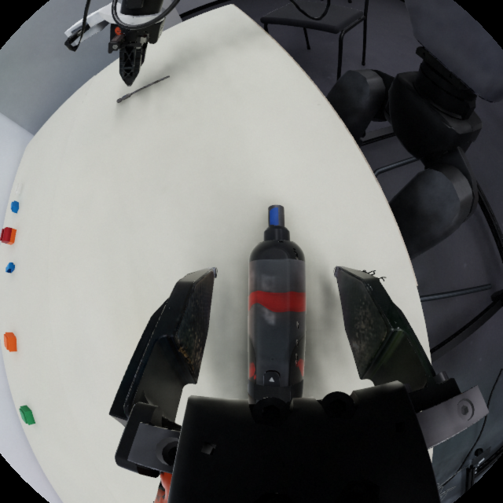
How big is the gap between the gripper tips and pixel (397, 279)? I need it in cm. Digits only.

9.0

Euclidean distance, fingertips → pixel (243, 126)? I need it in cm. Digits only.

14.5

As viewed from the wrist camera, by how much is pixel (115, 269) above or below the gripper's line? I need it in cm. Digits only. Positive means down.

4.3

Depth to pixel (115, 269), please. I need it in cm. Digits only.

18.3

